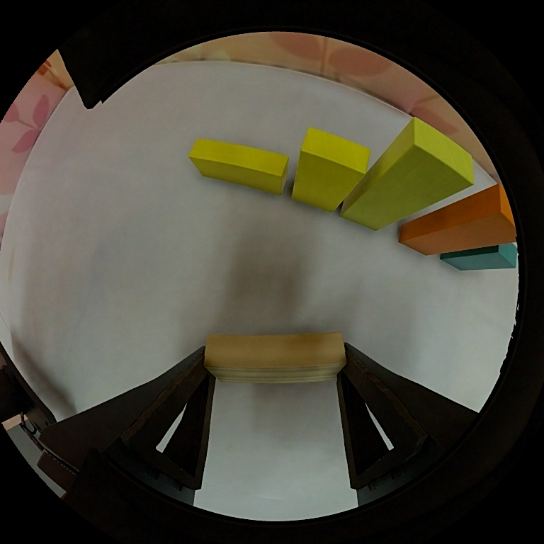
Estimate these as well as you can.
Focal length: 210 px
To point right at the long yellow block @ (374, 205), the image-frame shift for the gripper is up.
The straight-line distance between the gripper tips and the short yellow block @ (320, 176) is 0.09 metres.
From the hand's current position, the long yellow block @ (374, 205) is to the right.
Measured along the approach axis, the fingertips are short of the long yellow block @ (374, 205) by 0.03 metres.
